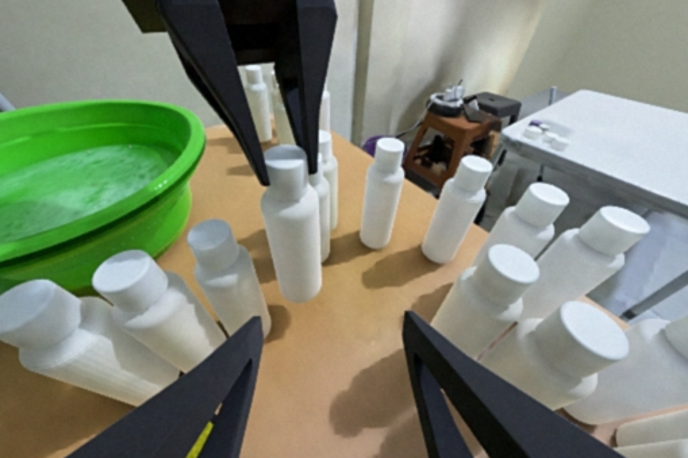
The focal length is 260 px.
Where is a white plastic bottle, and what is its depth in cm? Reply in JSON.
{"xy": [296, 226], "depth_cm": 15.3}
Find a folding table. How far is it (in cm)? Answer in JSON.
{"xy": [642, 170], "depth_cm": 83.5}
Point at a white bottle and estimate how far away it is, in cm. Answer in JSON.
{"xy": [491, 308], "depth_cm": 14.9}
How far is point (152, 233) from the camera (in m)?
0.257
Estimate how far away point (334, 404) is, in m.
0.199
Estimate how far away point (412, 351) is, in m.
0.093
